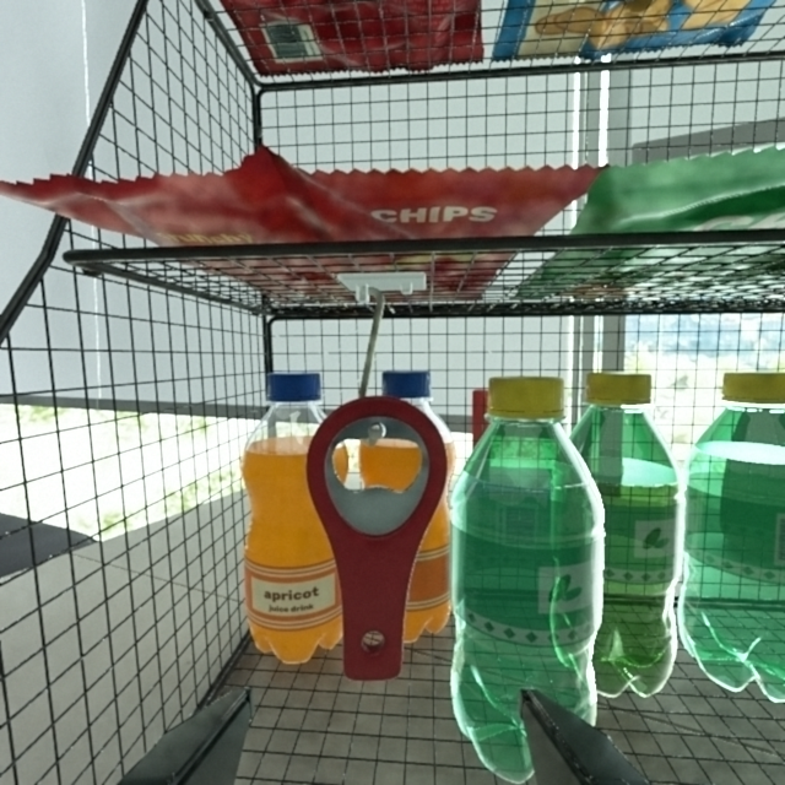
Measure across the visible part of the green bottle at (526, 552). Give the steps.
Real size ≈ 14.0 cm
Endpoints: (526, 419), (526, 779)
Apparent size = 779 - 419 = 360 px
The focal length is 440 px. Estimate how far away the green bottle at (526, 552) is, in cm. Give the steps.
Distance = focal length * real size / apparent size = 440 * 14.0 / 360 = 17.1 cm
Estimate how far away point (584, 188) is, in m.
0.102
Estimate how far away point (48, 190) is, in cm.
10.2
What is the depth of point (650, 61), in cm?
27.4
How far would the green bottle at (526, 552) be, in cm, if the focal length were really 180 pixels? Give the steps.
Distance = focal length * real size / apparent size = 180 * 14.0 / 360 = 7.0 cm
